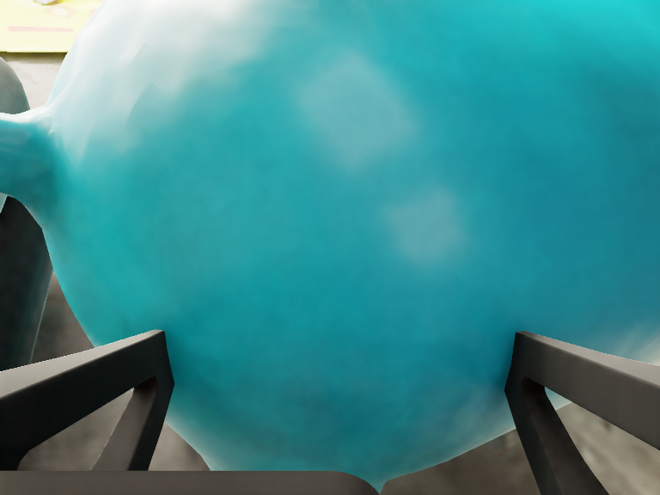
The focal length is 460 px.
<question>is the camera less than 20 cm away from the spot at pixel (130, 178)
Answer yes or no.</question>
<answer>yes</answer>
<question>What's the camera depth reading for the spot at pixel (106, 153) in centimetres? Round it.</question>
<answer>roughly 12 cm</answer>
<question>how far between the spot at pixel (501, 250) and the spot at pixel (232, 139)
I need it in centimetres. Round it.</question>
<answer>roughly 7 cm</answer>
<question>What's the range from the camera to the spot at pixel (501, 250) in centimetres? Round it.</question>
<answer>roughly 11 cm</answer>
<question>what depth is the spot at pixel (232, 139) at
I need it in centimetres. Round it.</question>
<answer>roughly 11 cm</answer>
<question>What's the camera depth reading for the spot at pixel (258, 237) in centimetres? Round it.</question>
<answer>roughly 10 cm</answer>
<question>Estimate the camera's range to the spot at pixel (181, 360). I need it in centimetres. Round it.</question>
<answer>roughly 12 cm</answer>
